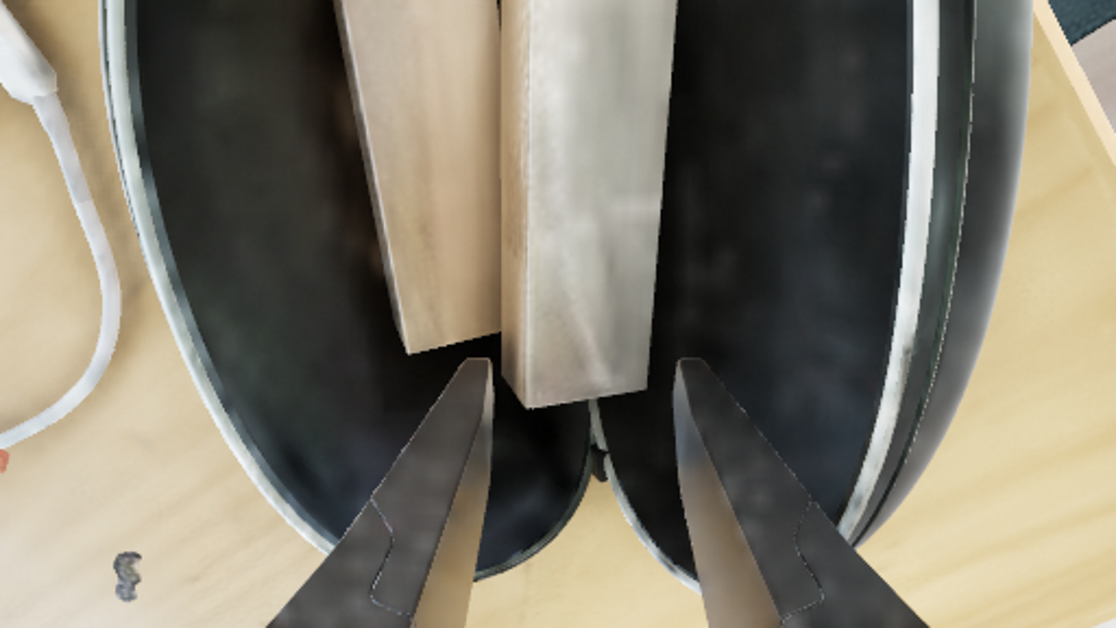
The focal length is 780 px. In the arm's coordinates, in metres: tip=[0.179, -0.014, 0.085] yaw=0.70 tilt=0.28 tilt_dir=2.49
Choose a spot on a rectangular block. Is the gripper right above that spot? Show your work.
Rectangular block: pixel (589, 321)
Where the gripper would land: (584, 357)
Offset right in the image ≈ 0.000 m
Offset up in the image ≈ 0.006 m
Image right, in the arm's axes = (cos(yaw), sin(yaw)) = (cos(0.70), sin(0.70)) = (0.765, 0.644)
Image up, in the arm's axes = (-sin(yaw), cos(yaw)) = (-0.644, 0.765)
Move = offset right × image right + offset up × image up = 0.000 × (0.765, 0.644) + 0.006 × (-0.644, 0.765) = (-0.004, 0.005) m
New position = tip + move = (0.179, -0.014) + (-0.004, 0.005) = (0.175, -0.009) m
Length of the move = √((-0.004)² + 0.005²) = 0.006 m
Lined up (within 0.02 m)? 0.006 < 0.02, so yes
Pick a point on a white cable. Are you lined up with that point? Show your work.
White cable: pixel (40, 79)
Where the gripper would land: (584, 357)
Offset right in the image ≈ -0.105 m
Offset up in the image ≈ 0.044 m
Image right, in the arm's axes = (cos(yaw), sin(yaw)) = (cos(0.70), sin(0.70)) = (0.765, 0.644)
Image up, in the arm's axes = (-sin(yaw), cos(yaw)) = (-0.644, 0.765)
Move = offset right × image right + offset up × image up = -0.105 × (0.765, 0.644) + 0.044 × (-0.644, 0.765) = (-0.109, -0.034) m
New position = tip + move = (0.179, -0.014) + (-0.109, -0.034) = (0.070, -0.048) m
Length of the move = √((-0.109)² + (-0.034)²) = 0.114 m
Lined up (within 0.02 m)? 0.114 ≥ 0.02, so no
